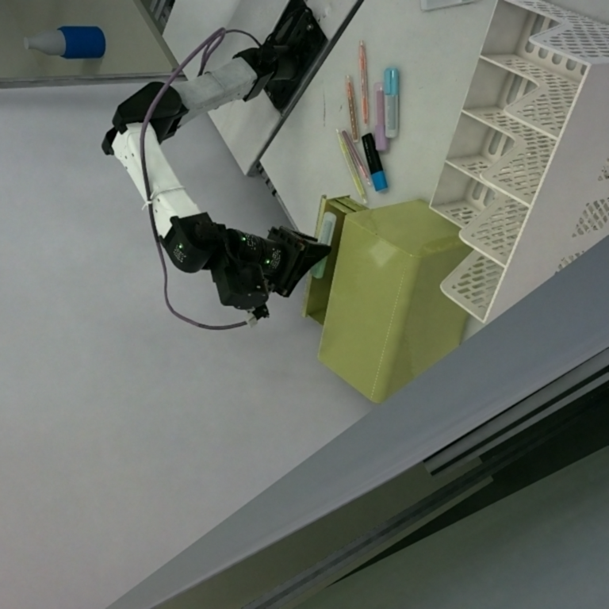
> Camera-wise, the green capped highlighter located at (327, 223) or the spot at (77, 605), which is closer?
spot at (77, 605)
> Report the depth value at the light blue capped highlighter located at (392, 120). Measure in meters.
1.31
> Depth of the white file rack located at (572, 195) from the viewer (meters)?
0.89
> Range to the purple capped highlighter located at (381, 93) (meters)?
1.31
